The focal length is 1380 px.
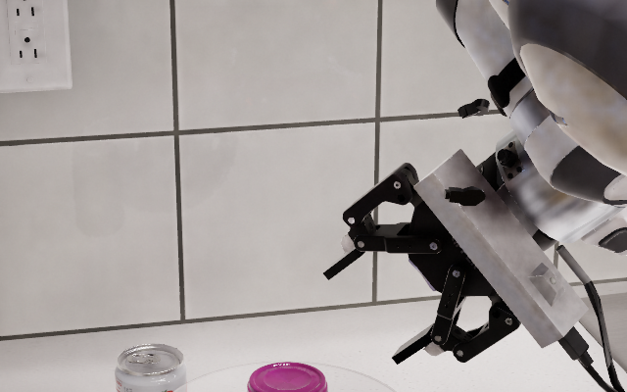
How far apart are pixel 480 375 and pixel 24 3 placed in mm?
545

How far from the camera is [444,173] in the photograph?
2.836ft

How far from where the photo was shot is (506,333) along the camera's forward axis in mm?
974

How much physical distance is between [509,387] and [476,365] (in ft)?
0.172

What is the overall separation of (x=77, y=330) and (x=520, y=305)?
63.3cm

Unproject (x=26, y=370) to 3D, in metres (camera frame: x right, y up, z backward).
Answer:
(-0.271, -0.165, -1.303)

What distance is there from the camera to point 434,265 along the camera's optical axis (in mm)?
982

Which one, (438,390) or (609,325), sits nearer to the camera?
(438,390)

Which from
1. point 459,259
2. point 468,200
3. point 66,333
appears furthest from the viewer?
point 66,333

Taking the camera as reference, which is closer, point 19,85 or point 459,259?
point 459,259

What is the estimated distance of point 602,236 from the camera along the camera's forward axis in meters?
0.941

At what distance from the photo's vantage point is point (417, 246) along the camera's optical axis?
97.4cm

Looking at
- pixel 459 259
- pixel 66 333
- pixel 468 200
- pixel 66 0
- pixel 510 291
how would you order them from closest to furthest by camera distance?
pixel 468 200
pixel 510 291
pixel 459 259
pixel 66 0
pixel 66 333

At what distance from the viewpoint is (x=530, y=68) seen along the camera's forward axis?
42.6 cm

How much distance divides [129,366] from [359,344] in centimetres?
33.1

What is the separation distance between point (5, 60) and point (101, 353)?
297 mm

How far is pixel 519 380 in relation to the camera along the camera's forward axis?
1287 mm

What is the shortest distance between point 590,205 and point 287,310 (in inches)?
22.88

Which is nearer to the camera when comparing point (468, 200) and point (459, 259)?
point (468, 200)

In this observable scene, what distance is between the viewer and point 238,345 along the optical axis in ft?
4.448

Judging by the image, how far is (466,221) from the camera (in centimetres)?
86.1

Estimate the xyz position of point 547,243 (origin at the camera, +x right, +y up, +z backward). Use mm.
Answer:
(158, -32, -931)

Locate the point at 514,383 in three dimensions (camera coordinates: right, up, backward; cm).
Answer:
(18.7, -17.5, -128.2)
